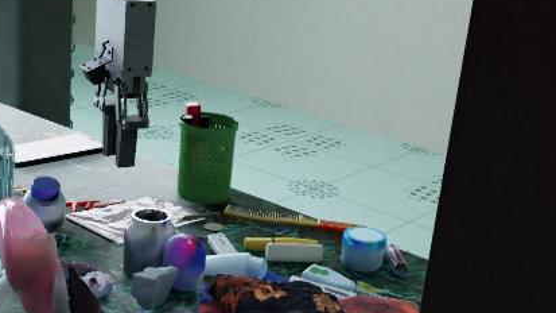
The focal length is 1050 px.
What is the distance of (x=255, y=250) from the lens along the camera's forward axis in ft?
4.297

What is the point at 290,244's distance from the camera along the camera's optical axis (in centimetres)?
127.8

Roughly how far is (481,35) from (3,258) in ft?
1.841

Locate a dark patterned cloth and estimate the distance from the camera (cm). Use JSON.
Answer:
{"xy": [295, 308], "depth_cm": 107.8}

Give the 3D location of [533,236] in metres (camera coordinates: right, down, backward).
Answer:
(0.120, 0.038, -0.491)

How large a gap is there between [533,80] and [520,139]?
2.8 cm

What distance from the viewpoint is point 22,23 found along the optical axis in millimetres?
1973

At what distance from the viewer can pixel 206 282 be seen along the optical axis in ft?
3.970

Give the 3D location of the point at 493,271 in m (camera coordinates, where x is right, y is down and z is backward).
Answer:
(0.105, 0.056, -0.508)

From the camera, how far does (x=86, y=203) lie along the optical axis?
138.8cm

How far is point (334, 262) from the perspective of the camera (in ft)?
4.276

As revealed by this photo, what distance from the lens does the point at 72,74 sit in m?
2.183

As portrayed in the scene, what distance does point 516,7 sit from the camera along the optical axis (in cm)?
47.7
